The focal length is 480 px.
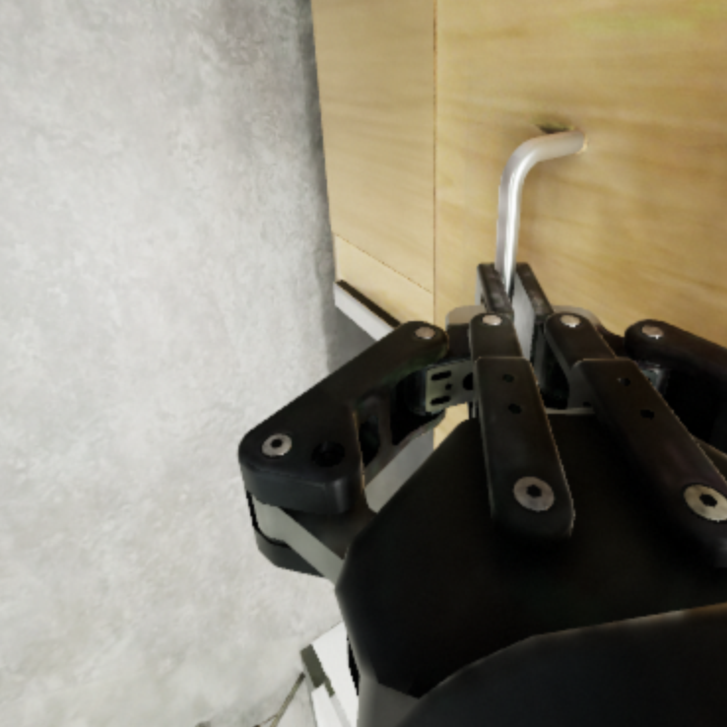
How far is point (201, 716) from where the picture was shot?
152.9 cm

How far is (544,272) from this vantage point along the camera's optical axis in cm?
17.5

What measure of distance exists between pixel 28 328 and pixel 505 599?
0.903 metres

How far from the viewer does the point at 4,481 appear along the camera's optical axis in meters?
0.907

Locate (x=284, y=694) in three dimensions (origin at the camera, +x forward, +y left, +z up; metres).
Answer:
(1.704, 0.219, -0.943)

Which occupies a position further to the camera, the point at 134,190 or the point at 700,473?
the point at 134,190

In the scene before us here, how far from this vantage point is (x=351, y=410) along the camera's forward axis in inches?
3.96

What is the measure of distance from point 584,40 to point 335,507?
14.4 centimetres

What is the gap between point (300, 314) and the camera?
3.378ft

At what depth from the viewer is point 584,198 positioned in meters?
0.146

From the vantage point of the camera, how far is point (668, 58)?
107mm

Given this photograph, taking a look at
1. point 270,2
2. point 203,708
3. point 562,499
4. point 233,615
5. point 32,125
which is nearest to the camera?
point 562,499

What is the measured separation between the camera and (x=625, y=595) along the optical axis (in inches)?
2.78

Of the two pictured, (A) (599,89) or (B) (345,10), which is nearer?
(A) (599,89)

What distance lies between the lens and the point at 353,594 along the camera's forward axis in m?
0.076

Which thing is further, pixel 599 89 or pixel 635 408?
pixel 599 89

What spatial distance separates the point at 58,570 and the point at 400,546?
1183mm

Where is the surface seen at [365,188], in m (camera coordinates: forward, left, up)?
(0.689, -0.006, 0.275)

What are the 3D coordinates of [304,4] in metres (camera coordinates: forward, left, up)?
(0.707, 0.100, 0.614)

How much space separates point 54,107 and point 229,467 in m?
0.778

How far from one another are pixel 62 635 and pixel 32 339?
2.176ft

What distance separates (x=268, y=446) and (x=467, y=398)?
5.8 cm

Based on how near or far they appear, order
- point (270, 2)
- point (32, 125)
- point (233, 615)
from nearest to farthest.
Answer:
point (32, 125) → point (270, 2) → point (233, 615)
